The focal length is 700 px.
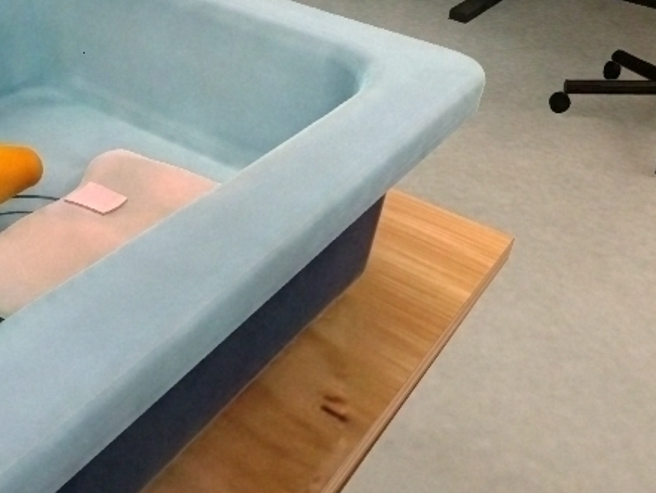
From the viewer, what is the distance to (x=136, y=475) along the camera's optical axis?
17.6 centimetres

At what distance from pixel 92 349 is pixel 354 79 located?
0.145 metres

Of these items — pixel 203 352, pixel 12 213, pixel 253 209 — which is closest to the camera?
pixel 203 352

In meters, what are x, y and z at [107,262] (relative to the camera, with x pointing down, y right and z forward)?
(0.003, -0.043, 0.137)

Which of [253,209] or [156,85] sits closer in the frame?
[253,209]

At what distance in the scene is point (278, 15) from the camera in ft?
0.834

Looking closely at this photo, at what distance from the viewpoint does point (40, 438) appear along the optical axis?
10.5 cm

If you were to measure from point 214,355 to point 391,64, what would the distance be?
0.109 m

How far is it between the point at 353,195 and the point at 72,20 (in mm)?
188

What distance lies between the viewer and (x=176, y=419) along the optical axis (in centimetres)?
18.1

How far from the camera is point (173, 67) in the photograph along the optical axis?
0.914 ft

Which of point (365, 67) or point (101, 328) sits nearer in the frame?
point (101, 328)

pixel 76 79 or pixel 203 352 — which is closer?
pixel 203 352

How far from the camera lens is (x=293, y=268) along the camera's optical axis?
159mm

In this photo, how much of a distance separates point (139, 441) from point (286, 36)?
0.148m

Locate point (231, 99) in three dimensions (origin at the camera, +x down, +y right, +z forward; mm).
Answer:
(-56, -37, 269)

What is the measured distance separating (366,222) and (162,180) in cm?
6.9

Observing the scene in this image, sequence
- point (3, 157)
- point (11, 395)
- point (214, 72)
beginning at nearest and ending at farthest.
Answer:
point (11, 395) < point (3, 157) < point (214, 72)

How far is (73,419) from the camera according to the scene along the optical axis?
0.109m

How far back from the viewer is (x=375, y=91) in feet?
0.693

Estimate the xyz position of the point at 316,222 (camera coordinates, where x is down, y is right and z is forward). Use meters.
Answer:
(-0.005, -0.003, 0.160)

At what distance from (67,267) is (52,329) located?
0.246 feet

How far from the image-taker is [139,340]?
0.122 m
